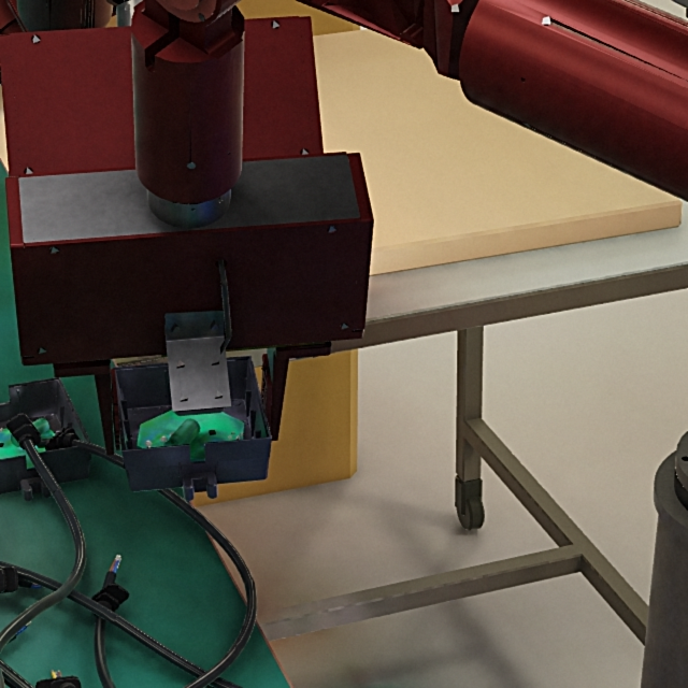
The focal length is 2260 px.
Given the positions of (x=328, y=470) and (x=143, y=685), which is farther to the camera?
(x=328, y=470)

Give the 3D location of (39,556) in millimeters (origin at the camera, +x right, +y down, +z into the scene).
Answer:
(-173, 120, 1284)

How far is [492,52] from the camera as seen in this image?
829 mm

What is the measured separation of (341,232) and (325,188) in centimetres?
2.3

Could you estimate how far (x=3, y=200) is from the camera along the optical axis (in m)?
1.735

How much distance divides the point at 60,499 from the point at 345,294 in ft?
1.050

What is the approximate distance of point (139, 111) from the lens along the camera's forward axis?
37.53 inches

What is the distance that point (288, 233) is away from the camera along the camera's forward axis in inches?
39.61

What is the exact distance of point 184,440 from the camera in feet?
3.681

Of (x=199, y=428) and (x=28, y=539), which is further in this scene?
(x=28, y=539)

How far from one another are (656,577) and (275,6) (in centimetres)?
124.5

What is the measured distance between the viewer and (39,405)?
1.422m

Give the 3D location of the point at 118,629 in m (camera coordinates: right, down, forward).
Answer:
(-0.121, 0.154, 1.218)

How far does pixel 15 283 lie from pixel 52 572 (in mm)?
306

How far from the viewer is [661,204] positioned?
2055mm

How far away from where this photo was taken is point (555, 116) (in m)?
0.822

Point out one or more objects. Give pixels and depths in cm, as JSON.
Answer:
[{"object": "trolley", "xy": [471, 309], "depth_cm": 194.6}, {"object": "black cord", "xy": [224, 662], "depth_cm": 116.8}]

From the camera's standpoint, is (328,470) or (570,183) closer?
(570,183)
